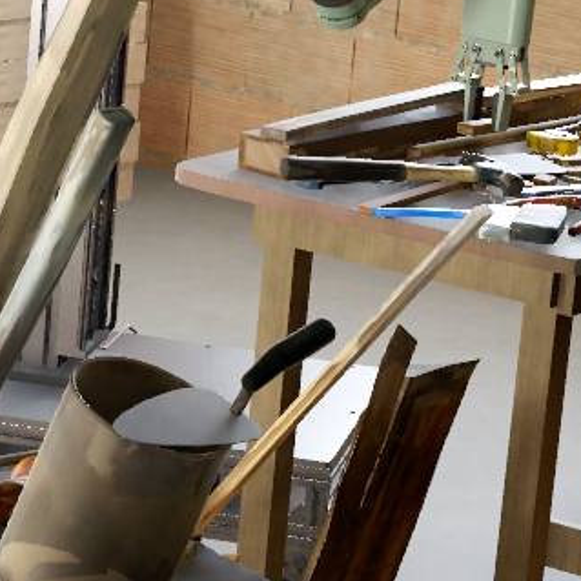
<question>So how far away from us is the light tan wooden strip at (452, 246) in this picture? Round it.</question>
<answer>around 3.8 meters</answer>
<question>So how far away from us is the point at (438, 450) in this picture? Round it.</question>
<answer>around 3.9 meters</answer>
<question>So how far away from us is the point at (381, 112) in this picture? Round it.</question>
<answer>around 4.4 meters</answer>
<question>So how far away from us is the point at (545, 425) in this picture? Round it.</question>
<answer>around 4.2 meters</answer>
